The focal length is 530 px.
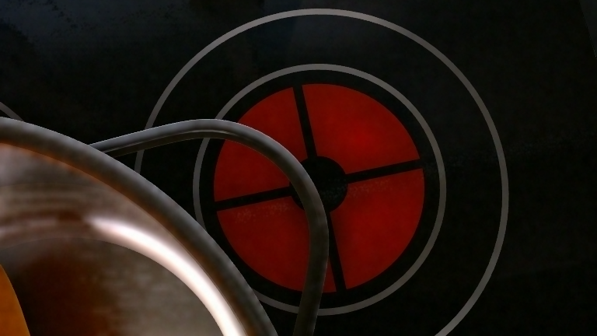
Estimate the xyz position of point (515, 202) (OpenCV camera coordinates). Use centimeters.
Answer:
(5.2, 0.8, 12.6)

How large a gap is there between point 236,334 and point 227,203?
30mm

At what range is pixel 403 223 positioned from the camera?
0.13 m

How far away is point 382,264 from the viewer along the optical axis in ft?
0.41

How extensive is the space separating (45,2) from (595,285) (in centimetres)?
15.3

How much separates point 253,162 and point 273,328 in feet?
0.20

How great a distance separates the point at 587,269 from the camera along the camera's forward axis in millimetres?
123

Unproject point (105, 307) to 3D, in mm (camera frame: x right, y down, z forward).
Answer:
(-45, 33, 123)

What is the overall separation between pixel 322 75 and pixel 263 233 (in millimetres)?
42

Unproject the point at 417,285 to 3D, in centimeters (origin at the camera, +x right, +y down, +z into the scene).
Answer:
(2.8, 2.7, 12.4)

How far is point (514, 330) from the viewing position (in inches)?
4.78

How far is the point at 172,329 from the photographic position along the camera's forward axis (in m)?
0.12

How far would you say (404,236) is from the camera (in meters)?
0.12

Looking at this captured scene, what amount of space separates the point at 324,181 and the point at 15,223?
7.5 centimetres

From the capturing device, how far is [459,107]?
0.427 ft

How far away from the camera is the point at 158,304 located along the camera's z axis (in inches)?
4.85

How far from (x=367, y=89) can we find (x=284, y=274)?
0.163 ft

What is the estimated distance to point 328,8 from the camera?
13.5cm
